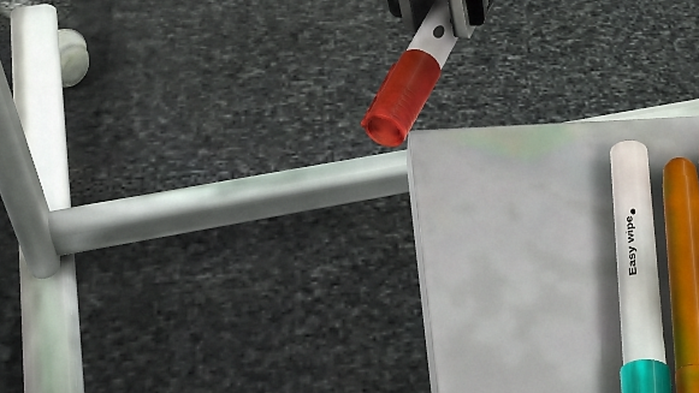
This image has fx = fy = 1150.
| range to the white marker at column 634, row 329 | 444 millimeters |
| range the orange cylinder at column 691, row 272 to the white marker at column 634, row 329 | 37 millimeters |
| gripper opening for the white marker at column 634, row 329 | 16 millimeters |
